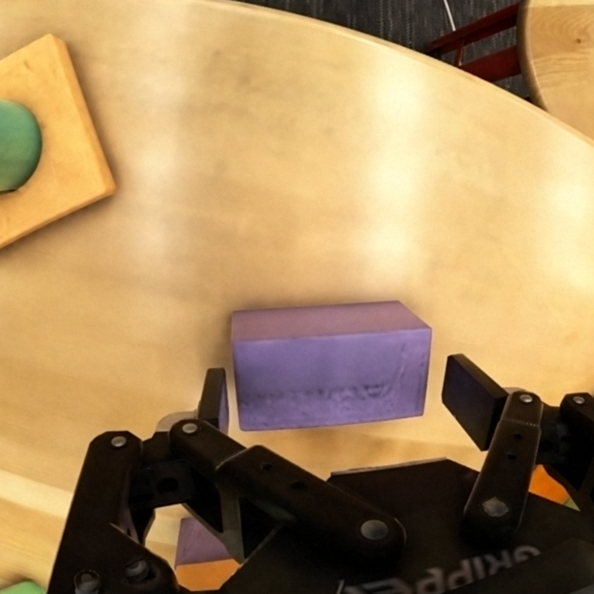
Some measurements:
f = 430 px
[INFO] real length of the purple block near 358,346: 7.5 centimeters.
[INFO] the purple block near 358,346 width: 5.1 centimeters.
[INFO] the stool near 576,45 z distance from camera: 40.6 centimeters.
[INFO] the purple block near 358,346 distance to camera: 15.1 centimeters.
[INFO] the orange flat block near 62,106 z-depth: 14.3 centimeters.
